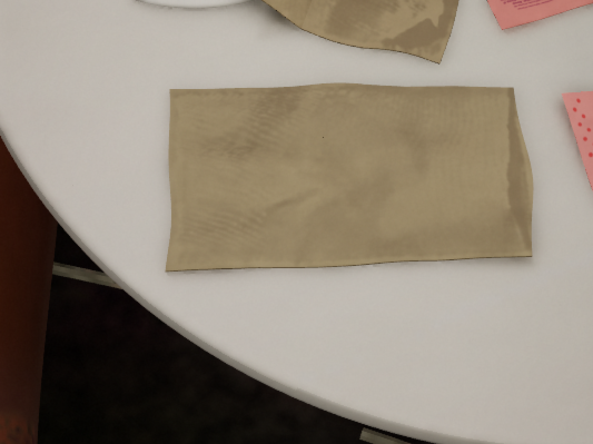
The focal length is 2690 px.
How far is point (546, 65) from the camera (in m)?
1.313
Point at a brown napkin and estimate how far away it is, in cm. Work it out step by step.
Pixel: (263, 186)
Endpoints: (169, 179), (531, 169)
Size in the image = sqrt((531 - 169)^2 + (179 - 169)^2) = 362 px
True size: about 17.2 cm
Depth = focal length * true size / size in the image = 2690 * 17.2 / 362 = 127.8 cm
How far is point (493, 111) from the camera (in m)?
1.295
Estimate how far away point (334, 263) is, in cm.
125.0
